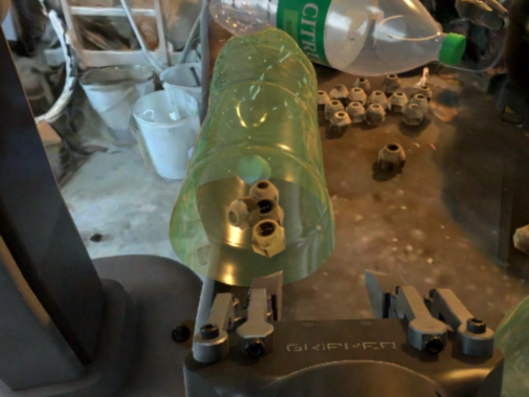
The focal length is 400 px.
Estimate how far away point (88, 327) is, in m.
0.701
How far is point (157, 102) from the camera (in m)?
1.540
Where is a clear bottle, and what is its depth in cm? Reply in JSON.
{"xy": [346, 24], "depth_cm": 43.4}
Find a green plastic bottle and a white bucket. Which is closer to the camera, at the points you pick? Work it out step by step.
Green plastic bottle: at (283, 140), depth ~ 25.7 cm
White bucket: at (162, 142), depth ~ 144.1 cm
Comparison: 25.7 < 144.1
Closer to the camera: green plastic bottle
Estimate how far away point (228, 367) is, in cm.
11.2
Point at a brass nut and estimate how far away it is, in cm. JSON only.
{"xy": [393, 160], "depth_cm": 37.8}
